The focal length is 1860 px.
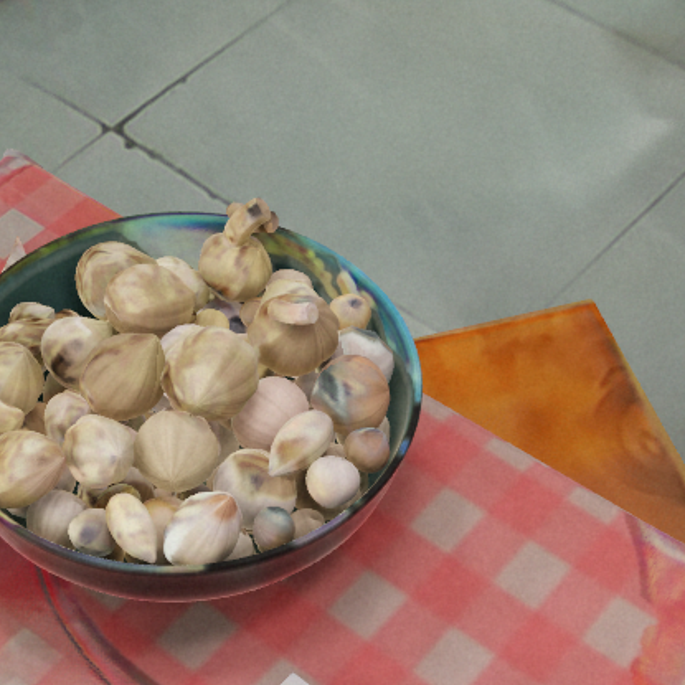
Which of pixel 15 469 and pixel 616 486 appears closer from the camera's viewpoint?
pixel 15 469

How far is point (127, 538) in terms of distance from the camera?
2.998 ft

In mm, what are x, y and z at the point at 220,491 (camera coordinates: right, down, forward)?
(-62, 76, 951)

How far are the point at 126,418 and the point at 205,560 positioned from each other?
0.330 feet

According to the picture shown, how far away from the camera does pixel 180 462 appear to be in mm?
933

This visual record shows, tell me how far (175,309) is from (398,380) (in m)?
0.130

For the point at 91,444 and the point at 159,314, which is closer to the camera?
the point at 91,444

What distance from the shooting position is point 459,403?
4.944ft

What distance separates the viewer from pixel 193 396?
0.940m

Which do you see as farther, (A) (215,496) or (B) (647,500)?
(B) (647,500)

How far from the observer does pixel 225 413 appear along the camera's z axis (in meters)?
0.954

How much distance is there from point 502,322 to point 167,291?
610 millimetres

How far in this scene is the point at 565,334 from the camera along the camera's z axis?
5.124ft

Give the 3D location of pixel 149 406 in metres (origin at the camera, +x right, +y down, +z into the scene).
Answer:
(-0.101, 0.034, 0.975)

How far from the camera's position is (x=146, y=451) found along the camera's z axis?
937mm

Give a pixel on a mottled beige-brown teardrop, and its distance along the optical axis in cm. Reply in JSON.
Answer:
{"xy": [12, 474], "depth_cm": 92.6}

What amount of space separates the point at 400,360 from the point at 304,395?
0.067 m

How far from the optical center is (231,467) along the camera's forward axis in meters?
0.949
